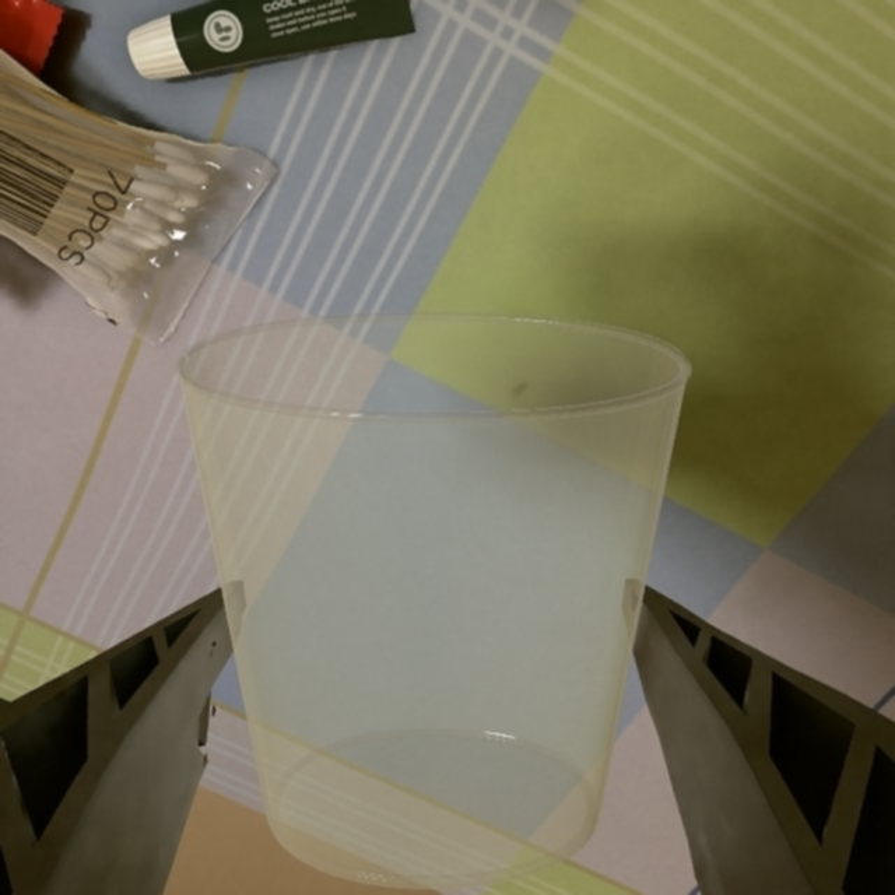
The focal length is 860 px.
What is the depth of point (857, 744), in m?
0.077
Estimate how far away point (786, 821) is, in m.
0.069
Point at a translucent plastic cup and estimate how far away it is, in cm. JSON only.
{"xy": [417, 688], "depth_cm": 9.7}
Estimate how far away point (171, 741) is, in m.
0.089
